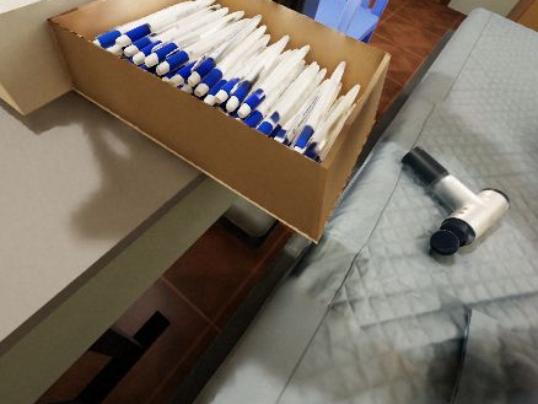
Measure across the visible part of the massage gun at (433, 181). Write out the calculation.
True span ≈ 20.2 cm
Edge pixels: (407, 152), (480, 234)
Span in the image = √((480 − 407)² + (234 − 152)²) = 110 px
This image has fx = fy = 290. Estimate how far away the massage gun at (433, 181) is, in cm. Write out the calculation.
Distance = focal length × true span ÷ span in the image = 290 × 20.2 ÷ 110 = 53.3 cm
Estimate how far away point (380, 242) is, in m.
0.53
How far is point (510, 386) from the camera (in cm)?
38.3
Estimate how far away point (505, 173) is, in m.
0.69
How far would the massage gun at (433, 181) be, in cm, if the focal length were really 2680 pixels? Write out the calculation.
Distance = focal length × true span ÷ span in the image = 2680 × 20.2 ÷ 110 = 492.1 cm
